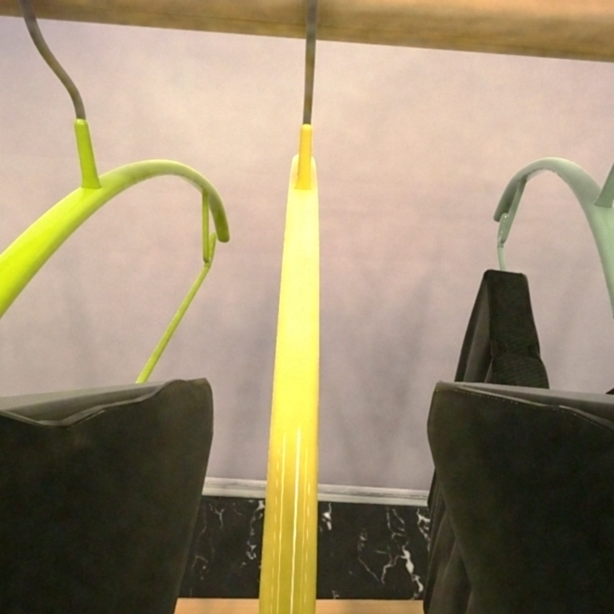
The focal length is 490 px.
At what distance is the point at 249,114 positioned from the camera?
1.609ft

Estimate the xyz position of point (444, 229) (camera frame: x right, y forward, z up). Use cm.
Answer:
(15.3, 54.8, 8.6)

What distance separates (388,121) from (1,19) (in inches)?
14.62

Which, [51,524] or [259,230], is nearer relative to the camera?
[51,524]

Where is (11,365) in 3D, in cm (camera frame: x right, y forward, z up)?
(-37.8, 63.3, -7.5)

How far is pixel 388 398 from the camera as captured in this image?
0.660 meters

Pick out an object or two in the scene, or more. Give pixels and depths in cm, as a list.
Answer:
- pale green hanger (510, 199): 40.2 cm
- yellow hanger (293, 463): 10.9 cm
- lime green hanger (19, 276): 13.7 cm

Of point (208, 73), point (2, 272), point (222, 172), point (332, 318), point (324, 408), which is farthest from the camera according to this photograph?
point (324, 408)

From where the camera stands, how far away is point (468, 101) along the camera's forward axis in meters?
0.485

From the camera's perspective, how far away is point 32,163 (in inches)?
20.16

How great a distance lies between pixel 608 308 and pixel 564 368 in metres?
0.092

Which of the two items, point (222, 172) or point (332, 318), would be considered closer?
point (222, 172)

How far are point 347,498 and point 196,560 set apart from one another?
220mm

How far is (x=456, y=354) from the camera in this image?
2.057ft

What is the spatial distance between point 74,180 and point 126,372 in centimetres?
24.7

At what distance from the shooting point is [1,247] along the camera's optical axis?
0.556m

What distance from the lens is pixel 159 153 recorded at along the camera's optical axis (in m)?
0.508

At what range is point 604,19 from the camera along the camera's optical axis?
0.150 metres
